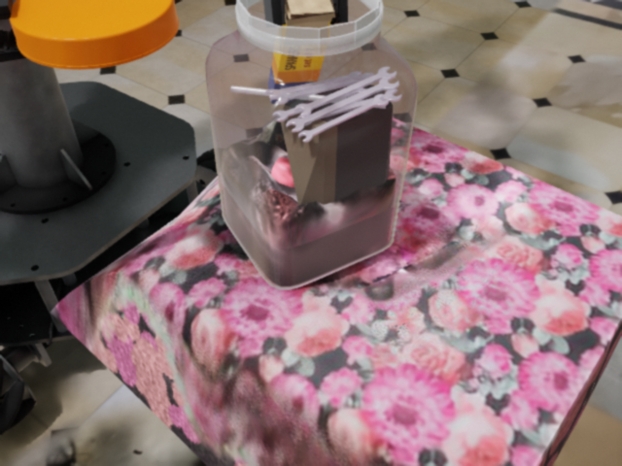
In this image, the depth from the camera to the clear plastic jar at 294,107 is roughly 435mm.
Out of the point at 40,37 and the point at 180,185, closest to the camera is the point at 40,37.
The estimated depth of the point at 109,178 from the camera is 1136mm.
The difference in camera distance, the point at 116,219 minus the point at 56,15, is 639mm.
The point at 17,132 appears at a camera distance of 1024mm.
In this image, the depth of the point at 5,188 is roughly 1097mm.
